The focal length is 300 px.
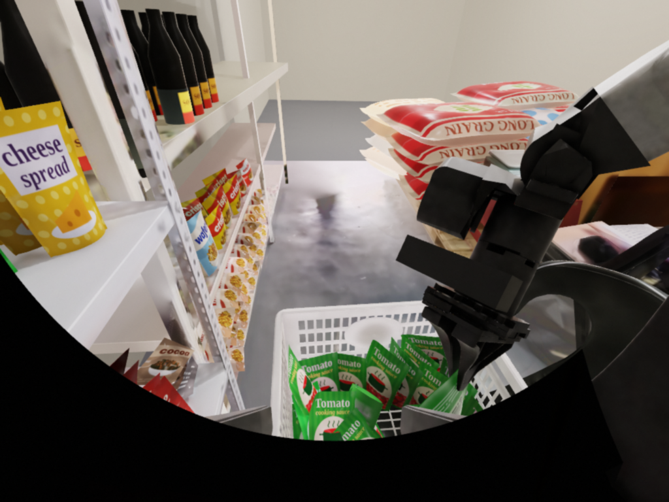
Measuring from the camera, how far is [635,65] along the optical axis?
20.1 centimetres

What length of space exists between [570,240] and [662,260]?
0.352m

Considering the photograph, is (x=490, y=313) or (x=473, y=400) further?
(x=473, y=400)

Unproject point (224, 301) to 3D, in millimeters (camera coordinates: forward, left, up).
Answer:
(1250, 458, -211)

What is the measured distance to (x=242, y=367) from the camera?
1.205 metres

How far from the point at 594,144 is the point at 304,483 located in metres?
0.276

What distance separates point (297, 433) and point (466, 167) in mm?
684

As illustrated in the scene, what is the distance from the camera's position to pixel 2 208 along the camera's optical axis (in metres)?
0.332

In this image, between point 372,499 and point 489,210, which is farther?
point 489,210

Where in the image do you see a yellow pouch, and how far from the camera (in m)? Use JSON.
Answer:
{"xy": [44, 162], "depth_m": 0.323}

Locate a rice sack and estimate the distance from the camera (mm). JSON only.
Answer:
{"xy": [449, 119], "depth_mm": 1765}

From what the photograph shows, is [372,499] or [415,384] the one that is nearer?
[372,499]

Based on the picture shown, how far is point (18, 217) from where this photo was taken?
345mm

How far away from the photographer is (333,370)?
0.757m

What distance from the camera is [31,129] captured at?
309 millimetres

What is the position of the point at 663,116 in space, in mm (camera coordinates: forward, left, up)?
(185, -202, 83)

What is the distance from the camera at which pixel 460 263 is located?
0.224 metres

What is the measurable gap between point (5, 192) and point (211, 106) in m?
0.811

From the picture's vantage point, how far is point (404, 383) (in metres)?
0.729
